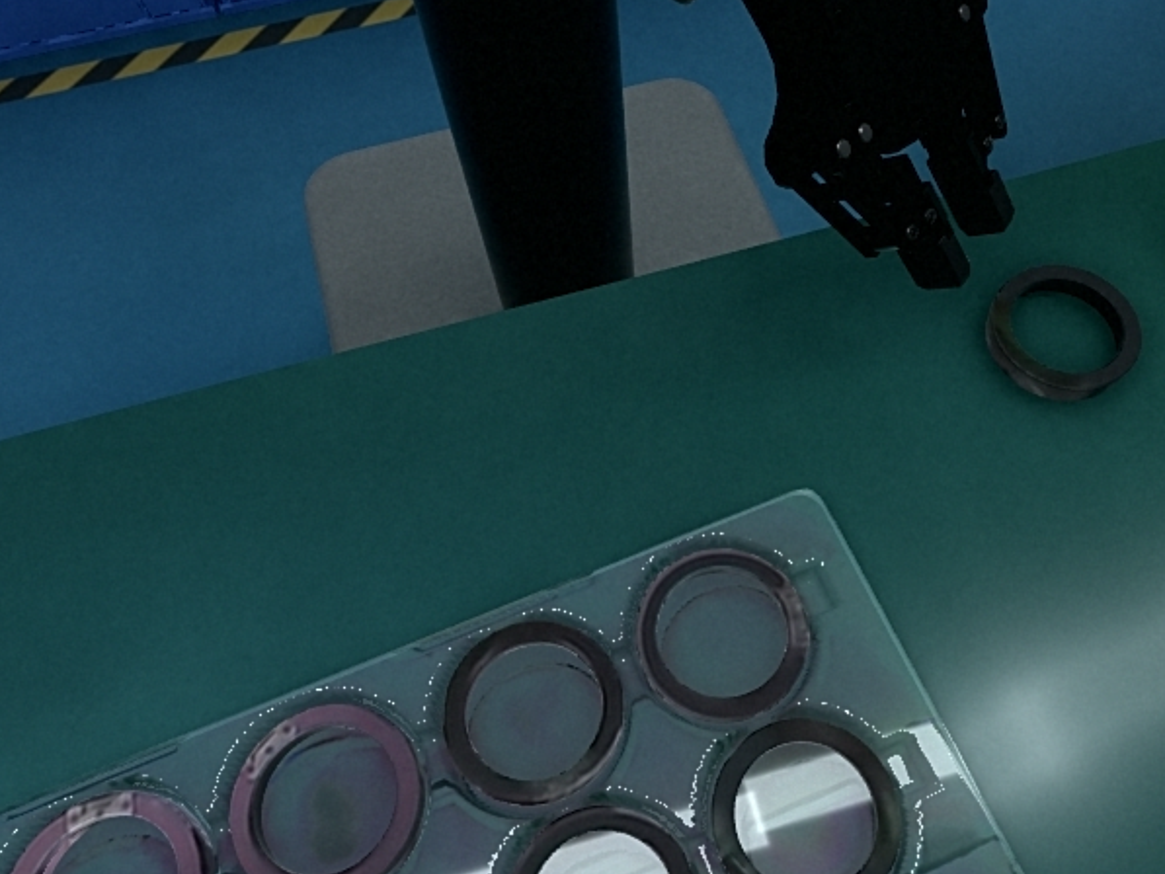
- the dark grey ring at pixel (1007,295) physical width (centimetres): 5.6
